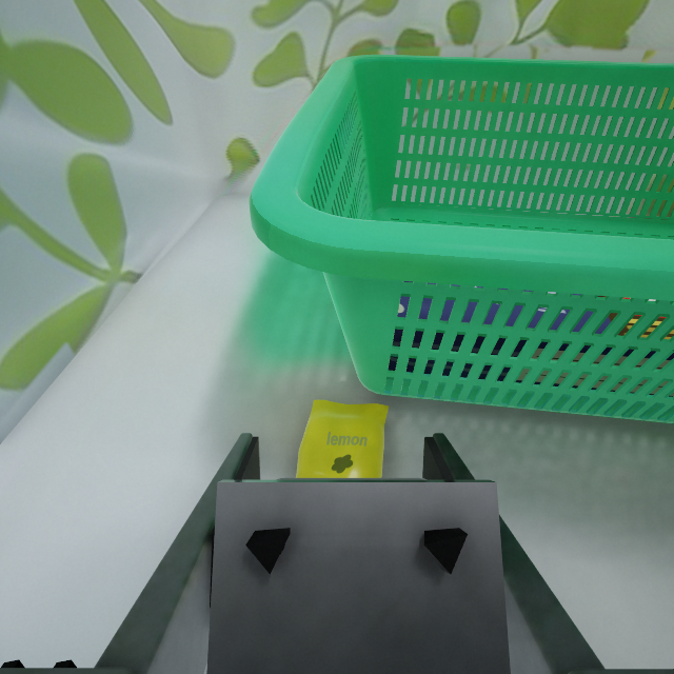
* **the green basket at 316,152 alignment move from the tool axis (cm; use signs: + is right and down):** [-1.0, -11.7]
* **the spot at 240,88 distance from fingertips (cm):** 29.9
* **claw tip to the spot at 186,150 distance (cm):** 27.4
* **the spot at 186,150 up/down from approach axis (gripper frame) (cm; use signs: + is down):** -14.9
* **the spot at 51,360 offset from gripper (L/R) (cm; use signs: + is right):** -14.7
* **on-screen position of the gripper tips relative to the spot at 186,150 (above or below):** below
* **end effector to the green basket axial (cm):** 4.7
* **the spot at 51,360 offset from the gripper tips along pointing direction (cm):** 6.9
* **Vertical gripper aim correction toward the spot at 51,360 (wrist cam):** up
